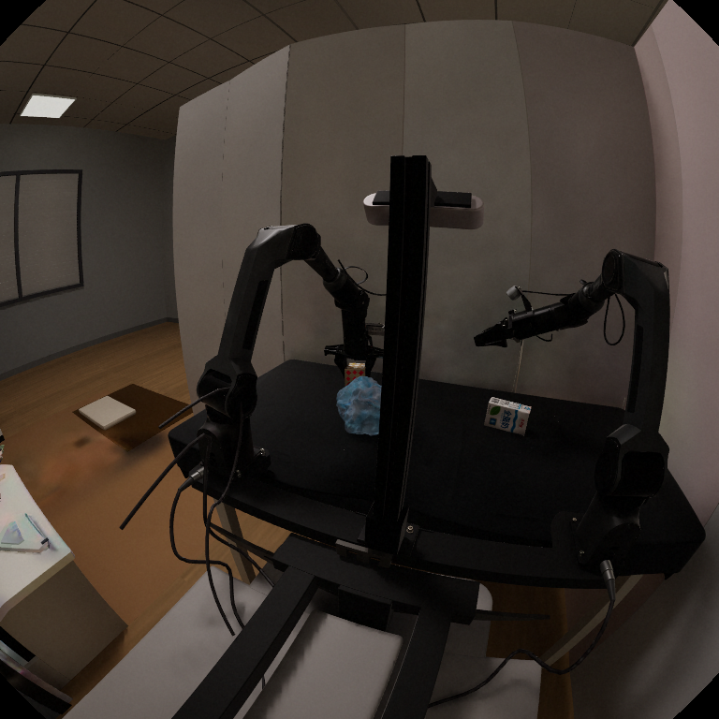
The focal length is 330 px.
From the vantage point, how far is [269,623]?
281 millimetres

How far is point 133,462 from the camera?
5.220 feet

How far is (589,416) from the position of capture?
2.596 feet

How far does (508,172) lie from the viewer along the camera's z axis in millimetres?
768

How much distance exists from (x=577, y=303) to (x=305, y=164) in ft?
3.032

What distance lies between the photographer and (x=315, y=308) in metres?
1.115

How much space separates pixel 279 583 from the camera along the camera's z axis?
1.112 feet

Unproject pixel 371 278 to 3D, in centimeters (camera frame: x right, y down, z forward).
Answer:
(3.7, -25.6, 101.8)

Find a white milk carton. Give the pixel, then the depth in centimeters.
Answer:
[509,417], 72.5 centimeters

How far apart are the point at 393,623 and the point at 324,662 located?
0.154 metres

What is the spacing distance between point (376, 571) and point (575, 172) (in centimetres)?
106.0

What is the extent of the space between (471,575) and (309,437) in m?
0.456

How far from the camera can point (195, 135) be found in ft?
3.950

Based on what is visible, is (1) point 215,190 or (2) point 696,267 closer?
(2) point 696,267

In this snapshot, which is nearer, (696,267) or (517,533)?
(517,533)

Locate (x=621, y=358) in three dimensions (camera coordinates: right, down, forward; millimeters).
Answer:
(817, -4, 799)

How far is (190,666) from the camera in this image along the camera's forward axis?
0.275 meters

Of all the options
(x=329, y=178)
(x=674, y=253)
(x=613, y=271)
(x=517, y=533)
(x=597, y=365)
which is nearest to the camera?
(x=613, y=271)
